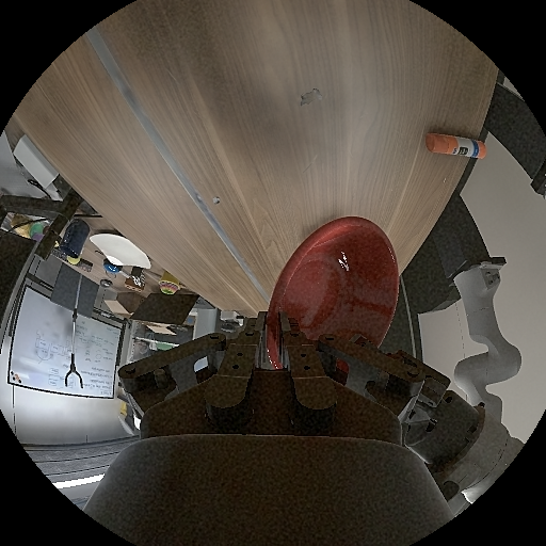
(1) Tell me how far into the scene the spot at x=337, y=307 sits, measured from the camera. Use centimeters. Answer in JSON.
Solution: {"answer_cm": 23.7}
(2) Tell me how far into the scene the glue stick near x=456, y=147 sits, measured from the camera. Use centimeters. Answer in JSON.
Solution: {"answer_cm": 16.8}
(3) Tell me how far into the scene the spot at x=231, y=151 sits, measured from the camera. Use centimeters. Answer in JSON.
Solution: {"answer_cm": 25.7}
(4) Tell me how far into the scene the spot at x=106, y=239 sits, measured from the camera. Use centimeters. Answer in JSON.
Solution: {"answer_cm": 52.5}
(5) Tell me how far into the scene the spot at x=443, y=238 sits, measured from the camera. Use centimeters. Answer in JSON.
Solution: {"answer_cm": 59.6}
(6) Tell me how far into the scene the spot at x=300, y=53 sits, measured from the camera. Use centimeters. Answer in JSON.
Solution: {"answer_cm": 13.1}
